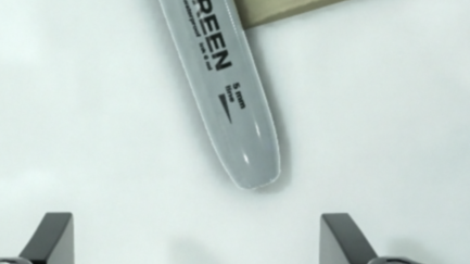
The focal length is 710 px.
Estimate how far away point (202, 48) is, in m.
0.220
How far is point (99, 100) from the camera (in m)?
0.237
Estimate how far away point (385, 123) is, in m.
0.242
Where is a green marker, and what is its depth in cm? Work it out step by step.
Pixel: (194, 11)
Endpoints: (185, 71), (249, 49)
Span in pixels = √((249 − 185)² + (71 − 49)²) = 68 px
Real span ≈ 2.1 cm
Distance from the camera = focal length × real span ÷ span in pixels = 710 × 2.1 ÷ 68 = 21.9 cm
